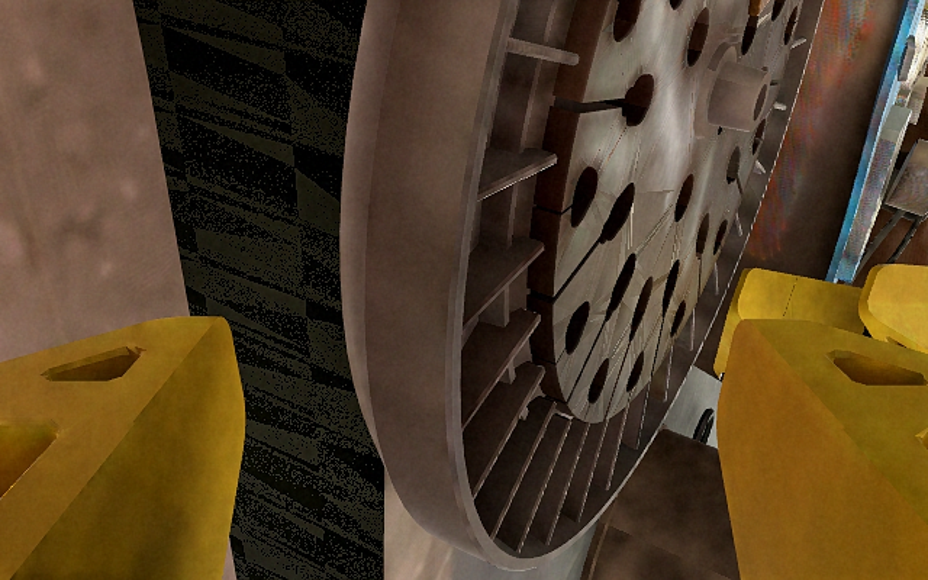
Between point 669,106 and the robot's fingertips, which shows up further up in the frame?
point 669,106

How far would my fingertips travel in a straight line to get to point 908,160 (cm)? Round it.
36 centimeters

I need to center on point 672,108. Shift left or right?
right

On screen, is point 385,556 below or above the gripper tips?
below

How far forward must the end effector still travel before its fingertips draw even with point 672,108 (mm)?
83 millimeters

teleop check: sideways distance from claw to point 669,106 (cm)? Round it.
3 centimeters right

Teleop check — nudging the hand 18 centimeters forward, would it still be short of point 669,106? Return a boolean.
false

